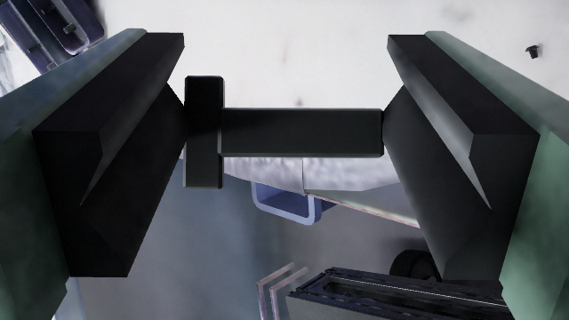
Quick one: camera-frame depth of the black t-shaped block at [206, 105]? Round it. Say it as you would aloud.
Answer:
ten centimetres
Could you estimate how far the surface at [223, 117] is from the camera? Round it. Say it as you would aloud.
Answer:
ten centimetres
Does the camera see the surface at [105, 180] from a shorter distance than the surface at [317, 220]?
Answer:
yep
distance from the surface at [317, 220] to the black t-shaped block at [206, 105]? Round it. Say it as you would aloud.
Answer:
ninety-six centimetres
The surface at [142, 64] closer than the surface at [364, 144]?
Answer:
yep
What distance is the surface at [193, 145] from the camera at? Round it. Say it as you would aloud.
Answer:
ten centimetres
